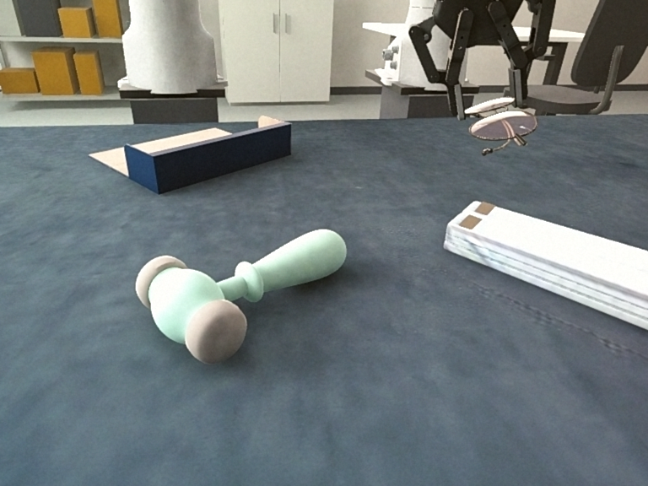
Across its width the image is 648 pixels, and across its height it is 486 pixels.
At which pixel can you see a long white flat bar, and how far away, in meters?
(582, 276), 0.284 meters

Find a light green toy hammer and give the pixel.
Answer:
(185, 305)

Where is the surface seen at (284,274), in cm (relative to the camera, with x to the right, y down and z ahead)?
(-2.4, 1.9, 27.1)

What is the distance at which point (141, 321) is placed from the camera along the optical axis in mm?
259

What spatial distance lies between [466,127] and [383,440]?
0.565 meters

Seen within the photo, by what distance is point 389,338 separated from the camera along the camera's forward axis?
25.5 cm

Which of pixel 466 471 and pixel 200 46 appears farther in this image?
pixel 200 46

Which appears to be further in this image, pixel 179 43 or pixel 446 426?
pixel 179 43

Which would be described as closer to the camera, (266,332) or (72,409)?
(72,409)

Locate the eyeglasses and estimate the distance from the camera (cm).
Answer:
(495,126), 40.4 cm

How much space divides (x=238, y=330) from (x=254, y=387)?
29 millimetres

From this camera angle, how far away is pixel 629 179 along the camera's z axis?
1.645 feet

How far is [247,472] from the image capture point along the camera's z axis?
18.2 cm

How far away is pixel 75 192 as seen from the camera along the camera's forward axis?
409 millimetres

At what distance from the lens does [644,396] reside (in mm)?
225

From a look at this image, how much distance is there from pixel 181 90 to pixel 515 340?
26.76 inches

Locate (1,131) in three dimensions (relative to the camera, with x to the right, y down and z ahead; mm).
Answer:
(-400, -139, 559)

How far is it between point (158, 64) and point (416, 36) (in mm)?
474

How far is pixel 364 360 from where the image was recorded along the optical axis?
0.785ft

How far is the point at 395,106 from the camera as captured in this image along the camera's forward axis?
0.929 metres
